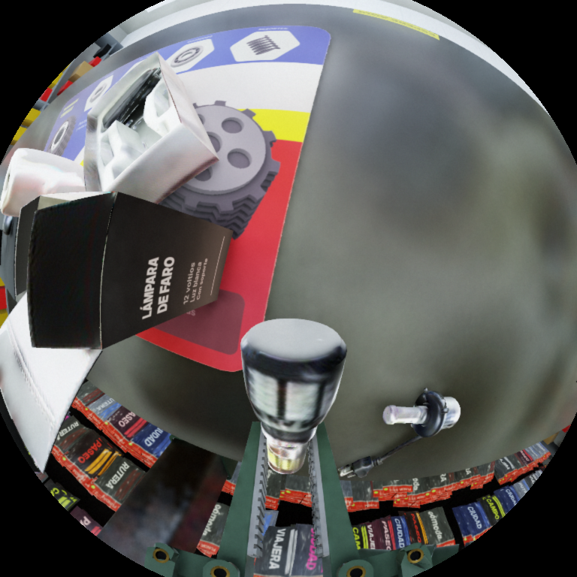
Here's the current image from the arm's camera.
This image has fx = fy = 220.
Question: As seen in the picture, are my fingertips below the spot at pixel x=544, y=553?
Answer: No.

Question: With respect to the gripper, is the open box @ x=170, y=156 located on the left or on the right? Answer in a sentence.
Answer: To grasp the open box @ x=170, y=156, the jaws have to slide left.

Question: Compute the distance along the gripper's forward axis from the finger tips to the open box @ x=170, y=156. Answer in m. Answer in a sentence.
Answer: Along the gripper's pointing direction, the open box @ x=170, y=156 lies ahead of the fingertips by 0.064 meters.

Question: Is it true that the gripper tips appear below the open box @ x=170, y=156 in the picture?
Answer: Yes.

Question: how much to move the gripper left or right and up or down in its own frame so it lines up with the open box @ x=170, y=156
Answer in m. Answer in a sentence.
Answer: The sideways and vertical offset from the gripper's axis to the open box @ x=170, y=156 is 0.081 meters to the left and 0.158 meters up.

